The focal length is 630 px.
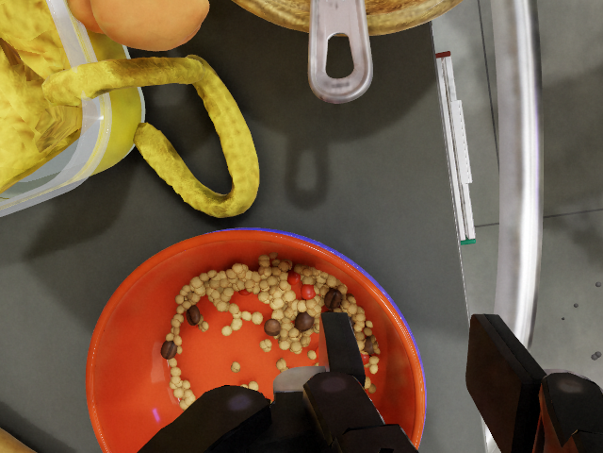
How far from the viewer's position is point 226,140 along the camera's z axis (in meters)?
0.284

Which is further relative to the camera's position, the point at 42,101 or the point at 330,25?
the point at 42,101

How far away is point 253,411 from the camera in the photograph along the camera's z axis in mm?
113

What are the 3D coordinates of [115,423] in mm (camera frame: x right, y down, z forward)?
(-82, 86, 277)

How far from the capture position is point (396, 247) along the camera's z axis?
29.1 cm

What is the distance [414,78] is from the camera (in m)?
0.277

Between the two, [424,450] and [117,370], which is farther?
[424,450]

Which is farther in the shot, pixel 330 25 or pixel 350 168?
pixel 350 168

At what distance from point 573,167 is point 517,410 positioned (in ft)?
3.428

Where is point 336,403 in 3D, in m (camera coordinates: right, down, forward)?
(0.006, 0.032, 0.115)

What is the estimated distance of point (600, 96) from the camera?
1.056 metres

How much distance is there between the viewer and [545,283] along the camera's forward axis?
3.678 feet

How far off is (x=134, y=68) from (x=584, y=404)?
0.193 metres

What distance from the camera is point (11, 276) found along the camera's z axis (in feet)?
1.069

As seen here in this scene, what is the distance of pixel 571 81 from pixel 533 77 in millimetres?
804

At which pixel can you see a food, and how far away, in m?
(280, 325), 0.288 m

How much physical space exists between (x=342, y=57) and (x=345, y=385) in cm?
19.1

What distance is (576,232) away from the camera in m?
1.098
